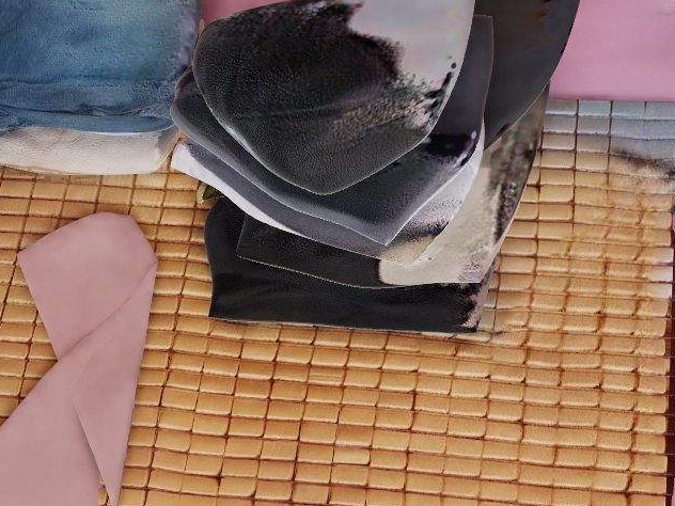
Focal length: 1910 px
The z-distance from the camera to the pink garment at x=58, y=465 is one hundred eighty-nine centimetres.
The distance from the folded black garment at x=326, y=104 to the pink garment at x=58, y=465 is forty-five centimetres.
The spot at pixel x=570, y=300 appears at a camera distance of one hundred ninety-seven centimetres.
